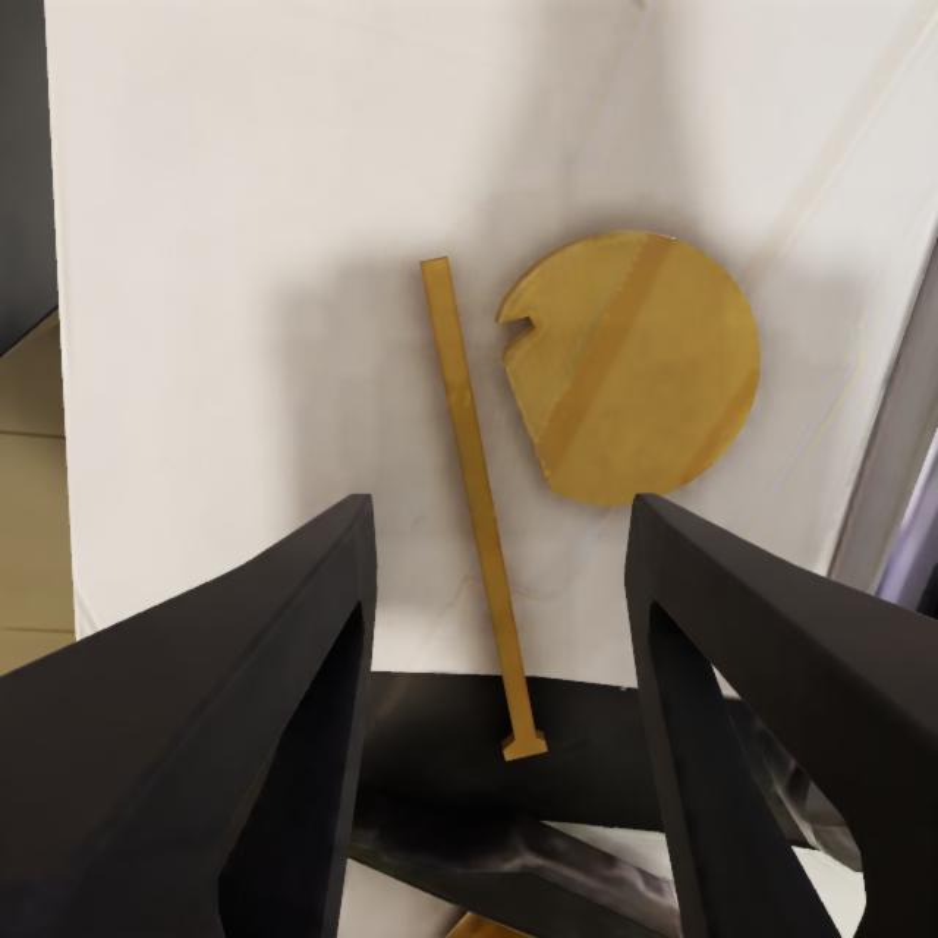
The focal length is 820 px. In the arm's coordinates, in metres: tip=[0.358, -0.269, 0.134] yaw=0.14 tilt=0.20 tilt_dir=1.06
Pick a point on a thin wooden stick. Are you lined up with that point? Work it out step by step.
Thin wooden stick: at (497, 584)
Where the gripper would land: (459, 414)
Error right in the picture ≈ 0.008 m
Error up in the picture ≈ -0.037 m
Picture right, in the arm's axes = (cos(yaw), sin(yaw)) = (cos(0.14), sin(0.14)) = (0.990, 0.140)
Picture up, in the arm's axes = (-sin(yaw), cos(yaw)) = (-0.140, 0.990)
Move = error right × picture right + error up × picture up = 0.008 × (0.990, 0.140) + (-0.037) × (-0.140, 0.990) = (0.013, -0.036) m
New position = tip + move = (0.358, -0.269) + (0.013, -0.036) = (0.371, -0.305) m
Distance to move = √(0.013² + (-0.036)²) = 0.038 m
Lined up (within 0.02 m)? 0.038 ≥ 0.02, so no
